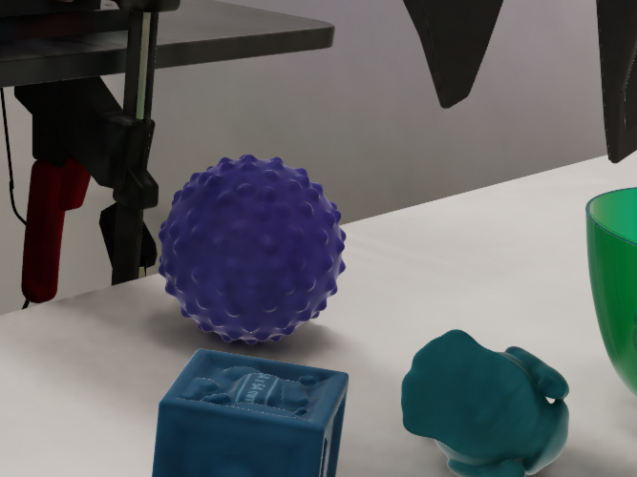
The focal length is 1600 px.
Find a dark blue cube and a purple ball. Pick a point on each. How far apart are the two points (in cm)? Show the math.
Dark blue cube: pixel (267, 476), depth ≈ 50.7 cm
Purple ball: pixel (236, 248), depth ≈ 68.3 cm
Offset across the image ≈ 7.4 cm
Depth offset = 68.3 - 50.7 = 17.6 cm
Straight-line distance = sqrt(offset across the image^2 + depth offset^2) = sqrt(7.4^2 + 17.6^2) = 19.1 cm
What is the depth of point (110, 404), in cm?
64.2
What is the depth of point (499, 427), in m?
0.576
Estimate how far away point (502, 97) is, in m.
1.348
